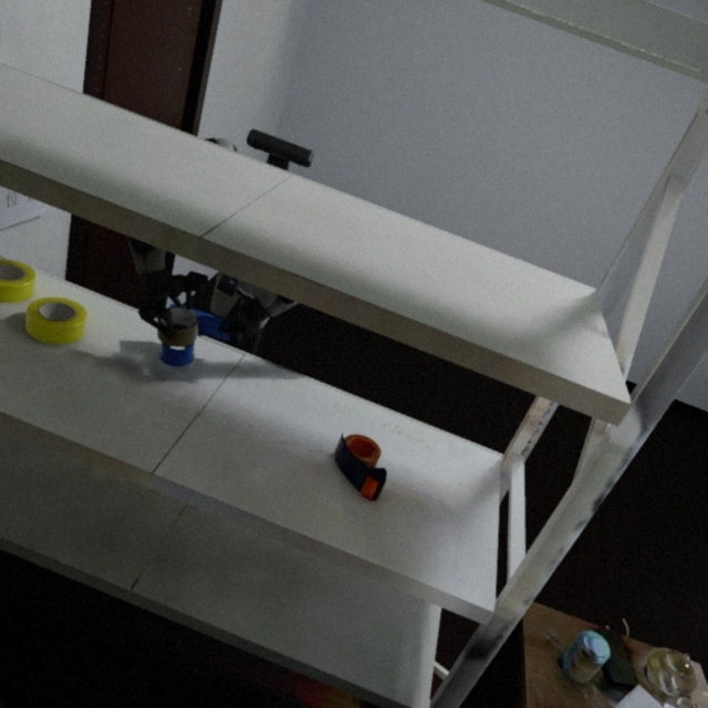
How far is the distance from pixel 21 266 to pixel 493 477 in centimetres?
126.4

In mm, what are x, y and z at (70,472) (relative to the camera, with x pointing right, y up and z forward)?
(-714, -299, 1677)

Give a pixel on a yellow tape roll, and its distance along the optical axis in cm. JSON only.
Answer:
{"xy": [34, 325], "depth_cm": 148.7}

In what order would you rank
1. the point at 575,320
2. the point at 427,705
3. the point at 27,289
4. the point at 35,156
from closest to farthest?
the point at 35,156 < the point at 575,320 < the point at 427,705 < the point at 27,289

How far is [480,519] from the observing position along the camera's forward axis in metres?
1.459

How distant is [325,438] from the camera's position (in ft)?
5.005

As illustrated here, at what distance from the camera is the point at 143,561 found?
153.0 cm

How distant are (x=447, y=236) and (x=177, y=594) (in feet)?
3.249

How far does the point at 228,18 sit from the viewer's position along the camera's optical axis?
9.323 ft

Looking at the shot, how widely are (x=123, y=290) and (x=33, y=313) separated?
1517mm

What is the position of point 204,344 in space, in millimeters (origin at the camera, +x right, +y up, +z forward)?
(-379, 24, 1688)

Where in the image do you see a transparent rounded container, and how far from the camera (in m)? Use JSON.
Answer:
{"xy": [664, 670], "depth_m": 1.705}

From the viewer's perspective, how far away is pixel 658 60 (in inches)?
47.47

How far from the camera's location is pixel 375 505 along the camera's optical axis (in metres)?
1.395

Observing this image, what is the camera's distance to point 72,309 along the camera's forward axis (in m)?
1.564

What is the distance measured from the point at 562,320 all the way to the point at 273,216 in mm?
557

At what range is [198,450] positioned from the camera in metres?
1.367

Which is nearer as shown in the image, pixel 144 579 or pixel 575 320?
pixel 575 320

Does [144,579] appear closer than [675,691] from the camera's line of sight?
Yes
